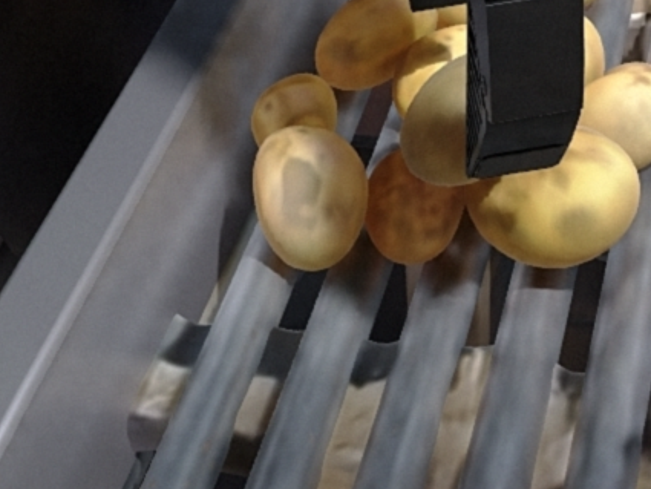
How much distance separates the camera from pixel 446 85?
469mm

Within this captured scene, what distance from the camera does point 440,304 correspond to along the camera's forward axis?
1.573 ft

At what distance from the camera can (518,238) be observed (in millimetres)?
467

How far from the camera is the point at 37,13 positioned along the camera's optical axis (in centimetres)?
87.1

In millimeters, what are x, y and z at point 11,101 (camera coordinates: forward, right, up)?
(910, -199, 91)

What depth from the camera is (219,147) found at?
0.521 metres

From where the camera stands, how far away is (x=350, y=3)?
0.568 meters

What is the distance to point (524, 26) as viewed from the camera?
37.4cm

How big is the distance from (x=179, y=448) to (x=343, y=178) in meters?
0.108

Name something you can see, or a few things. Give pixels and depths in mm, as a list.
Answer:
- potato [288, 190]: 480 mm

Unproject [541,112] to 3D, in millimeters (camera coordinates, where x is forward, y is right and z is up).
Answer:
(389, 57, 35)

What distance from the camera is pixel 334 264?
501 millimetres
